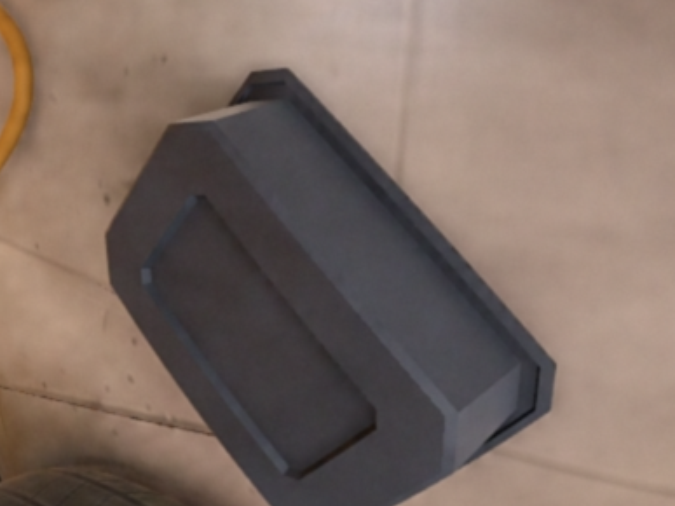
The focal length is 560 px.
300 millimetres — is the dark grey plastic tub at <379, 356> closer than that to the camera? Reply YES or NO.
YES

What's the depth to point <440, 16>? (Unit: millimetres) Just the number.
191

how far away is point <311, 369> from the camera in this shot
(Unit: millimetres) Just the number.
188

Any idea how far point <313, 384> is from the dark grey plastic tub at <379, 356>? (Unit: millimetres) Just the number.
31

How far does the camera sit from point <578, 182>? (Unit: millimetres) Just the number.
181

